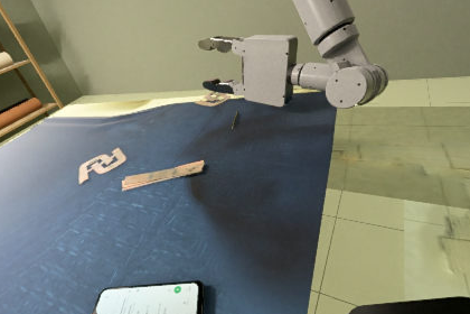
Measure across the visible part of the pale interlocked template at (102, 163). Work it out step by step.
Real size ~ 12.9 cm
Opposite edges: (79, 174), (123, 154)
Apparent size = sqrt((123 - 79)**2 + (174 - 154)**2) = 48 px
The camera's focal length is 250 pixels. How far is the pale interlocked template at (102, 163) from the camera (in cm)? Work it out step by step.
Depth = focal length * real size / apparent size = 250 * 12.9 / 48 = 67.2 cm
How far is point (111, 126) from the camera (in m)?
0.90
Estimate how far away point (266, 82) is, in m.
0.63
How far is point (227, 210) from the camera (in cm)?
44.8
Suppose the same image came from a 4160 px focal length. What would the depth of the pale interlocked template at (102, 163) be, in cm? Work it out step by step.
Depth = focal length * real size / apparent size = 4160 * 12.9 / 48 = 1118.0 cm
